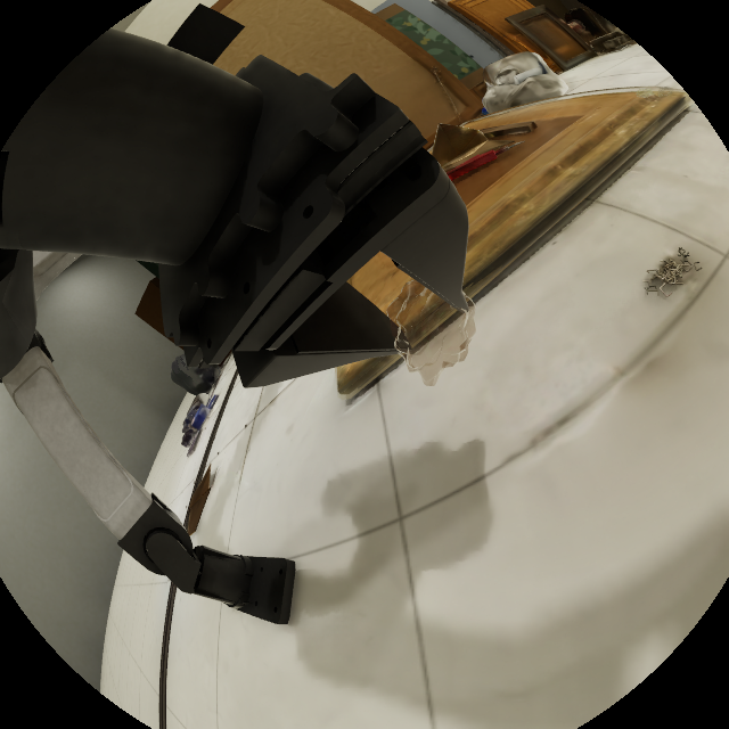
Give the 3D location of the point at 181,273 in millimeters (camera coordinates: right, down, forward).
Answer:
(-48, -24, 63)

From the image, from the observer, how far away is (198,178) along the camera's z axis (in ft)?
0.139

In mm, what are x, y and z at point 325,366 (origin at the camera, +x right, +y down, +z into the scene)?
(-14, 1, 102)

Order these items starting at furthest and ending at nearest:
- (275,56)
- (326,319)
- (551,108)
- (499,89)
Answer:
(275,56)
(499,89)
(551,108)
(326,319)

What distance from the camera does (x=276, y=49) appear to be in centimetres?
60.5

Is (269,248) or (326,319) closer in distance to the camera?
(269,248)

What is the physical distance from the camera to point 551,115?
311 mm

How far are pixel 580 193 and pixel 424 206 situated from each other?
289 mm

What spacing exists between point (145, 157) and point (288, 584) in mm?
299

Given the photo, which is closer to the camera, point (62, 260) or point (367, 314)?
point (367, 314)

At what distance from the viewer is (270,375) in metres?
0.087

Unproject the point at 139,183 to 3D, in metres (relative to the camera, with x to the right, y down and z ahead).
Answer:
(-0.041, -0.033, 0.035)

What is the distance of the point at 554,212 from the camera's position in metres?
0.211

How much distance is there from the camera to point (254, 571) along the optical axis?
0.806ft

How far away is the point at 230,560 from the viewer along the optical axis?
0.245 meters

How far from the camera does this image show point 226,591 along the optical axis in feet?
0.700

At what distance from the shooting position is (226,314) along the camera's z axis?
0.190 ft

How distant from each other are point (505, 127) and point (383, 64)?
0.701m

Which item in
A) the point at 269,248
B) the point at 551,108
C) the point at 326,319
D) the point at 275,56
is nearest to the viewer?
the point at 269,248

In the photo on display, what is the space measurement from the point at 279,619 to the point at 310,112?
0.312m

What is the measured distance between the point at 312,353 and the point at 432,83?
119.9cm

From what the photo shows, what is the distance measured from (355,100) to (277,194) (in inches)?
0.90

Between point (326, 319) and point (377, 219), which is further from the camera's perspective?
point (326, 319)
